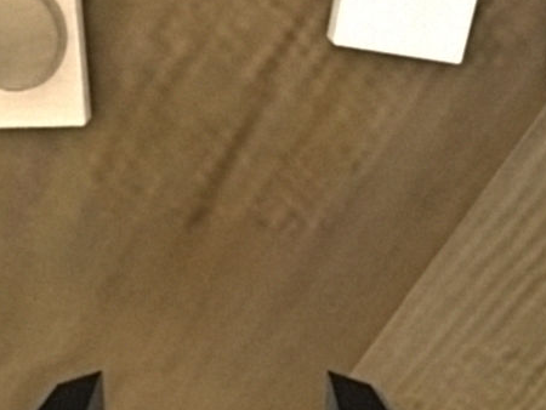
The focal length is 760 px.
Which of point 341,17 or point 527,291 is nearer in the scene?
point 341,17

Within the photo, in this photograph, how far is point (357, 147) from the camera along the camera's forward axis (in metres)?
0.20

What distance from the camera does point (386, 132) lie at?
0.650ft

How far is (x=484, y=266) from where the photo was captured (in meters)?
0.21

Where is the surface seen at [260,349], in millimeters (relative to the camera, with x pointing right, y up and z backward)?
(-4, -41, -216)

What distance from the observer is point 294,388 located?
0.723 feet

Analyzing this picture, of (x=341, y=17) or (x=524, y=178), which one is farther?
(x=524, y=178)

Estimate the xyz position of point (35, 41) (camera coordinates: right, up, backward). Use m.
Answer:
(-0.052, 0.036, -0.163)

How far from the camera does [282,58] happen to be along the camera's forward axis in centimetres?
19.1

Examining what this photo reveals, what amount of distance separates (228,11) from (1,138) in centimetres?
6.7

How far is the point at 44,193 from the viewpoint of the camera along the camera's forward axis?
0.654ft

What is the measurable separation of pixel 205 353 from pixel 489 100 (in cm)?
10.3

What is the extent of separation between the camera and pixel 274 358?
217mm

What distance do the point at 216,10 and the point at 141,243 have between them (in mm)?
65

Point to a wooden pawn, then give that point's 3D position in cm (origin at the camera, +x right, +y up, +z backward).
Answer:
(13, 40), at (-5.3, 3.4, -15.2)

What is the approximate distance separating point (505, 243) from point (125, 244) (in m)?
0.10

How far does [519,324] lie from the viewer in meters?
0.22
